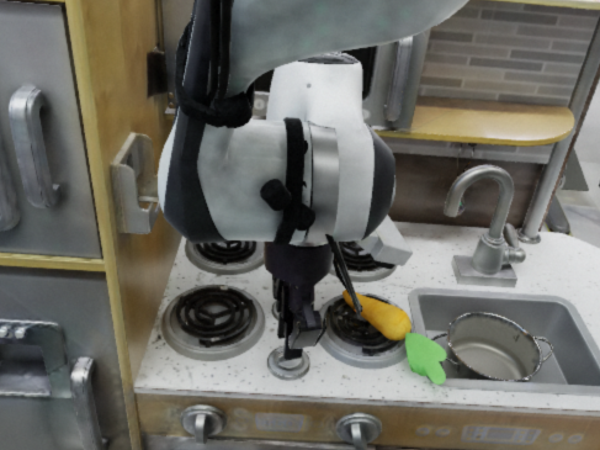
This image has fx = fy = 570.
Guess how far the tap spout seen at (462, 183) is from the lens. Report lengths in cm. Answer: 77.3 cm.
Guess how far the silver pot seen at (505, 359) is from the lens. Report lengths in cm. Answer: 82.9 cm.
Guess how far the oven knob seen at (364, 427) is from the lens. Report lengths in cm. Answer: 69.0 cm.
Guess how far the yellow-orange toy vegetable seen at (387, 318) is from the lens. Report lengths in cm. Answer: 71.4 cm.
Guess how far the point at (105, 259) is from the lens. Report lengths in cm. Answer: 55.9 cm.
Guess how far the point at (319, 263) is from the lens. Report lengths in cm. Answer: 57.5 cm.
